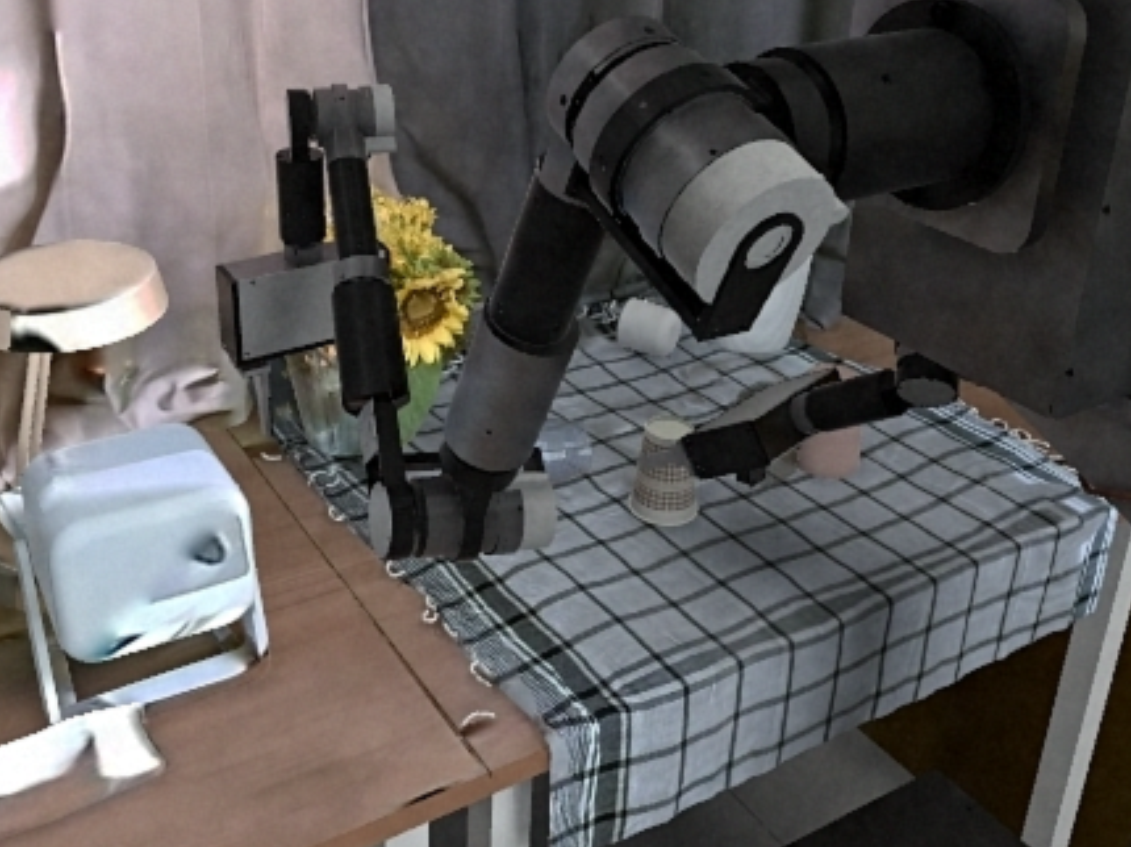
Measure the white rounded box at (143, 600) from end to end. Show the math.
True size ≈ 23.5 cm
Edges: (114, 434), (164, 712)
Apparent size = √((164 − 114)² + (712 − 434)²) = 282 px
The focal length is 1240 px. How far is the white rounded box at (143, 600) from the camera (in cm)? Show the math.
Depth = focal length × true size / apparent size = 1240 × 23.5 / 282 = 103.3 cm
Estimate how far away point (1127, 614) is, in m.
1.525
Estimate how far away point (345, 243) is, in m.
1.005
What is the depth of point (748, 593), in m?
1.179
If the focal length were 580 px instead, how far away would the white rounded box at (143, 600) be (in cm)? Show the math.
Depth = focal length × true size / apparent size = 580 × 23.5 / 282 = 48.3 cm
